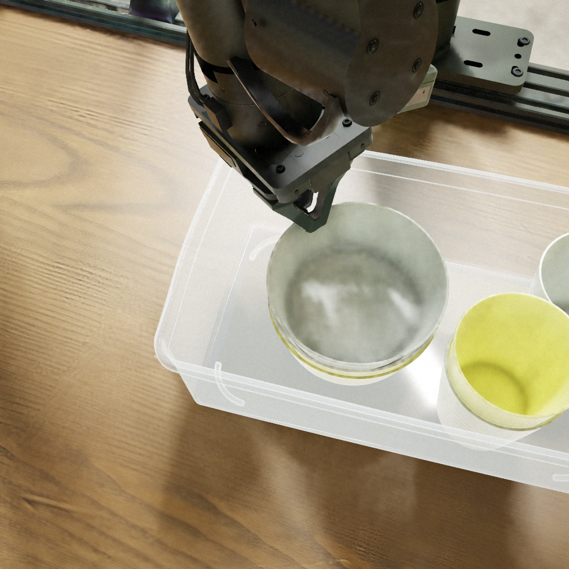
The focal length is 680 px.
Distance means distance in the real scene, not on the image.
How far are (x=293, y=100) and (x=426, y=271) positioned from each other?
0.174m

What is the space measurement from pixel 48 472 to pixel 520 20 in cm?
167.8

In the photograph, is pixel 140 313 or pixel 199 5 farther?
pixel 140 313

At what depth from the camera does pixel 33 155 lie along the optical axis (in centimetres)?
59.9

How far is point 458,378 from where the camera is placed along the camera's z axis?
1.263 ft

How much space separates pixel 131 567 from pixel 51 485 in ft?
0.259

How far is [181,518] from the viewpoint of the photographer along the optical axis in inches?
17.77

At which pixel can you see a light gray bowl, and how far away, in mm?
(338, 280), 495 mm

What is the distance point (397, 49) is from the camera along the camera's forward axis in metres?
0.267

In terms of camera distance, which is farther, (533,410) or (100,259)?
(100,259)

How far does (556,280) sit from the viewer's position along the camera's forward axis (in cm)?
49.3

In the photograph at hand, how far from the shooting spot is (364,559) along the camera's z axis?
1.436 feet

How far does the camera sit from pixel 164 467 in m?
0.468

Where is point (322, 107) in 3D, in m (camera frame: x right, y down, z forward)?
(0.021, -0.098, 0.378)

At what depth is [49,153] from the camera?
1.970ft

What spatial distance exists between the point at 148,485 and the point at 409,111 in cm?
39.0

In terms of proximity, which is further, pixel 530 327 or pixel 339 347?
pixel 339 347

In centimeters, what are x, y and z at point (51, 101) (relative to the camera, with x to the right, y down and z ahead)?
(-21.5, -16.8, 62.9)
